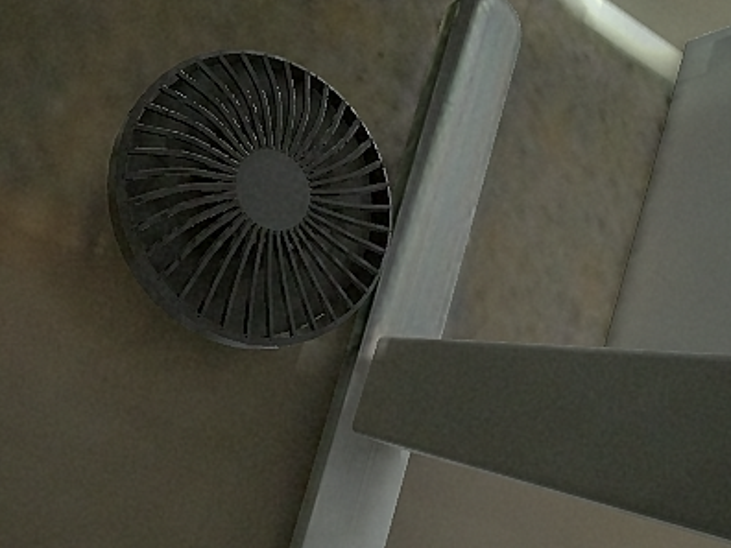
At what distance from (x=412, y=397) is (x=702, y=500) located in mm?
232

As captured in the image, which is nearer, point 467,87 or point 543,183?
point 467,87

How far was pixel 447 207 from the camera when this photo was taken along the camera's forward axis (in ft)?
2.182

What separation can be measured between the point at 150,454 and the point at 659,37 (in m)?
0.655

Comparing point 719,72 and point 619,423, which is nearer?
point 619,423

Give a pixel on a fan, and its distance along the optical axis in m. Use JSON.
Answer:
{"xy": [216, 141], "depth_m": 0.507}

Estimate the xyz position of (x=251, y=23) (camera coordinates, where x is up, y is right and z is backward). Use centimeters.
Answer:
(19.7, -9.0, -61.7)

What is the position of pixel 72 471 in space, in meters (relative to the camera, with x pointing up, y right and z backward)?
(-0.138, -0.205, -0.533)

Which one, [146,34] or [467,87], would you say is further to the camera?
[467,87]

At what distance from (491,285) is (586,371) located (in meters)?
0.295

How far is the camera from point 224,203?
1.653 ft

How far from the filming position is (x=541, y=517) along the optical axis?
744 mm

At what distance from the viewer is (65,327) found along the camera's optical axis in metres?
0.535

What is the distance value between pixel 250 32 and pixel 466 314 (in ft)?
0.993

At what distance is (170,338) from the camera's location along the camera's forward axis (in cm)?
57.3

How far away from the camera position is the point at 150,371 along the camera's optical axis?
564 millimetres

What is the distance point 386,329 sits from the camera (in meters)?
0.631

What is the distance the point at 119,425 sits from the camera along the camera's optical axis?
55.1 centimetres
